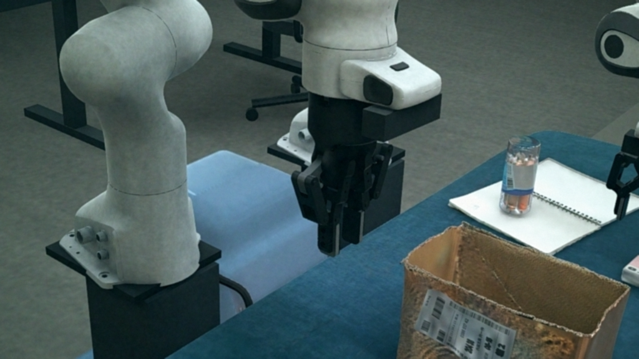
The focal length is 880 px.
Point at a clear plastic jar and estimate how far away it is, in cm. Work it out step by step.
Location: (513, 202)
Endpoints: (502, 181), (534, 186)
Size in the image = sqrt((534 - 502)**2 + (186 - 181)**2) = 32 px
True size ~ 5.2 cm
Distance from the camera = focal length * true size / size in the image = 880 * 5.2 / 32 = 143.0 cm
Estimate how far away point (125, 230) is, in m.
1.223
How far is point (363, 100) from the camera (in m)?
0.791
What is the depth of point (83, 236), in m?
1.269
